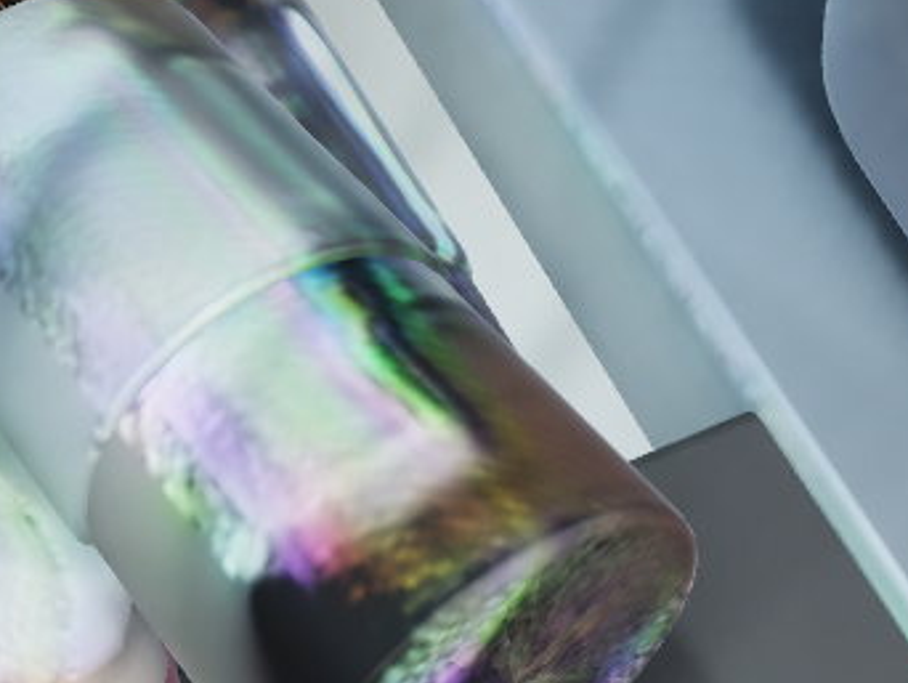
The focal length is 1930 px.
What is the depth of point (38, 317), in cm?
25.8
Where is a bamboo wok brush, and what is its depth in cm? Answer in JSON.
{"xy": [322, 461], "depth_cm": 22.9}
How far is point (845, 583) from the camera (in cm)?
28.4
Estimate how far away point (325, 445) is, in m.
0.230
